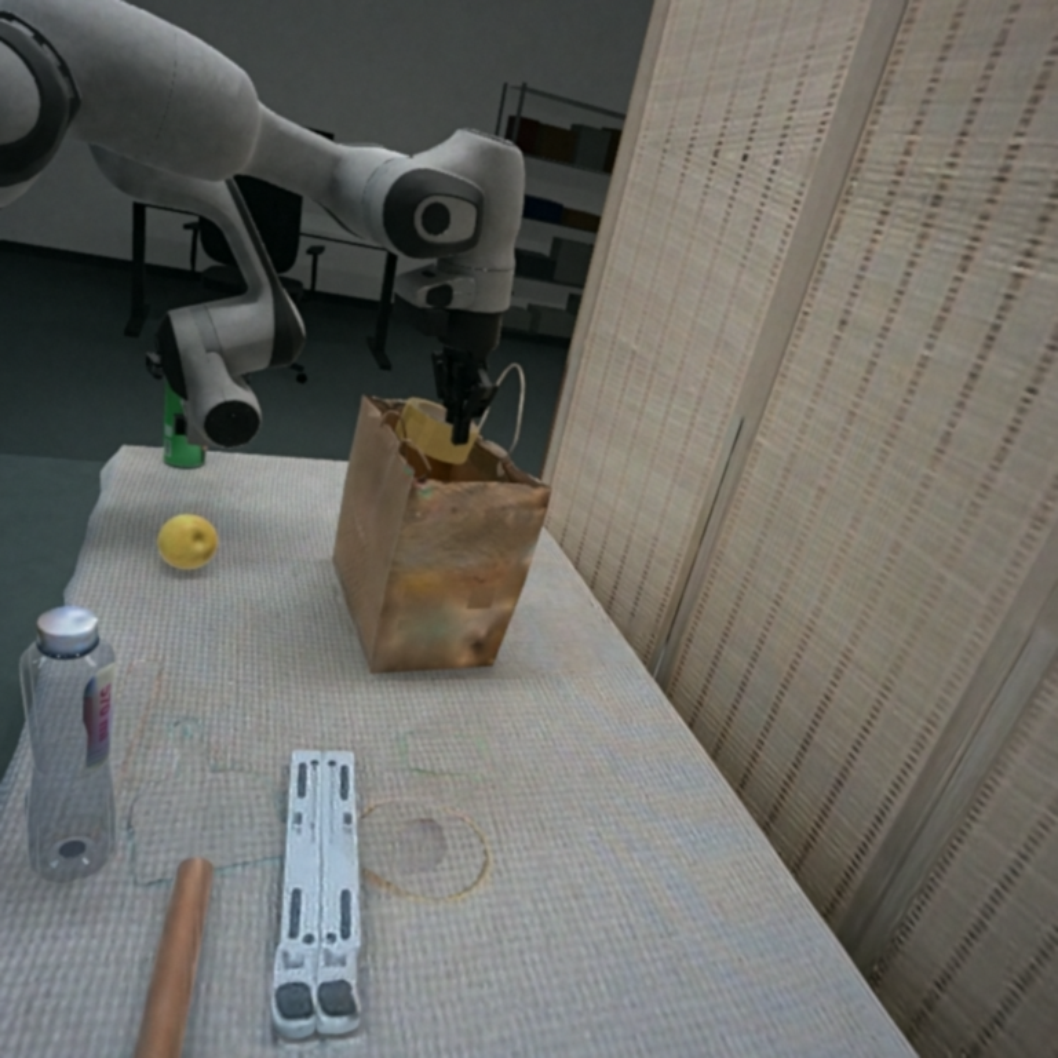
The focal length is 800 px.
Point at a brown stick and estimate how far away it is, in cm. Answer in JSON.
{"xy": [161, 1024], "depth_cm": 53.6}
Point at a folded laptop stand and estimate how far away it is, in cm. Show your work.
Location: (328, 838)
Endpoints: (283, 894), (359, 894)
Apparent size = 359 - 283 = 76 px
Actual size ≈ 6.2 cm
Distance from the camera = focal length · actual size / apparent size = 800 · 6.2 / 76 = 65.3 cm
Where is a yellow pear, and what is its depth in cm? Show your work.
Location: (192, 550)
Endpoints: (168, 522), (208, 562)
Apparent size = √((208 - 168)² + (562 - 522)²) = 57 px
Actual size ≈ 7.3 cm
Distance from the camera = focal length · actual size / apparent size = 800 · 7.3 / 57 = 102.5 cm
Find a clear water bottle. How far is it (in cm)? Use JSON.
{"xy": [73, 740], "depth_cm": 59.2}
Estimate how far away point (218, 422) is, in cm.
101.2
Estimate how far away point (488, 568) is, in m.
0.957
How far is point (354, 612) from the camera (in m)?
1.055
